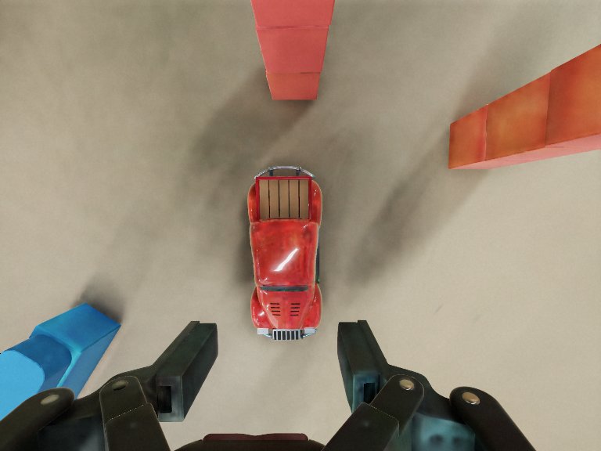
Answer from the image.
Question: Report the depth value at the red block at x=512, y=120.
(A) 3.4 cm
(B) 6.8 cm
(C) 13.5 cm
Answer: (C)

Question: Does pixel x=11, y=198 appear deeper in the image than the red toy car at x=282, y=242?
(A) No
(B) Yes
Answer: (B)

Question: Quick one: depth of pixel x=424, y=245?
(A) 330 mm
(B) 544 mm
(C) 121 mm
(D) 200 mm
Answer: (D)

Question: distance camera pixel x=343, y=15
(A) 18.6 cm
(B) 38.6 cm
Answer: (A)

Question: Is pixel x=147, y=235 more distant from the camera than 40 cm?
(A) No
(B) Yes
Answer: (A)

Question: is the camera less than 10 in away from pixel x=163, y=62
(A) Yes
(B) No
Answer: (A)

